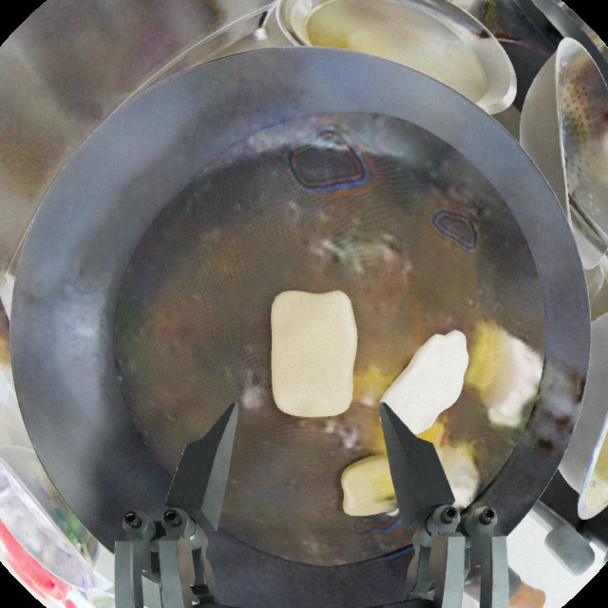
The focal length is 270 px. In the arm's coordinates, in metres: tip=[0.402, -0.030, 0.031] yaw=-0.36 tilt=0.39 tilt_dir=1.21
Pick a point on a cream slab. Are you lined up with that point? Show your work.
Cream slab: pixel (306, 359)
Spot straight below the gripper: (308, 385)
Gap right in the picture ≈ 0.000 m
Gap up in the picture ≈ 0.015 m
Picture right, in the arm's axes = (cos(yaw), sin(yaw)) = (cos(-0.36), sin(-0.36)) = (0.936, -0.352)
Picture up, in the arm's axes = (-sin(yaw), cos(yaw)) = (0.352, 0.936)
Move = gap right · picture right + gap up · picture up = 0.000 · (0.936, -0.352) + 0.015 · (0.352, 0.936) = (0.005, 0.014) m
Goal = tip + move = (0.402, -0.030) + (0.005, 0.014) = (0.407, -0.016) m
Distance to move = √(0.005² + 0.014²) = 0.015 m
Lined up (within 0.02 m)? 0.015 < 0.02, so yes
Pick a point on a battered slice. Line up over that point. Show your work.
Battered slice: pixel (441, 353)
Spot straight below the gripper: (308, 385)
Gap right in the picture ≈ 0.085 m
Gap up in the picture ≈ 0.015 m
Picture right, in the arm's axes = (cos(yaw), sin(yaw)) = (cos(-0.36), sin(-0.36)) = (0.936, -0.352)
Picture up, in the arm's axes = (-sin(yaw), cos(yaw)) = (0.352, 0.936)
Move = gap right · picture right + gap up · picture up = 0.085 · (0.936, -0.352) + 0.015 · (0.352, 0.936) = (0.085, -0.016) m
Goal = tip + move = (0.402, -0.030) + (0.085, -0.016) = (0.487, -0.046) m
Distance to move = √(0.085² + (-0.016)²) = 0.086 m
Lined up already (within 0.02 m)? 0.086 ≥ 0.02, so no
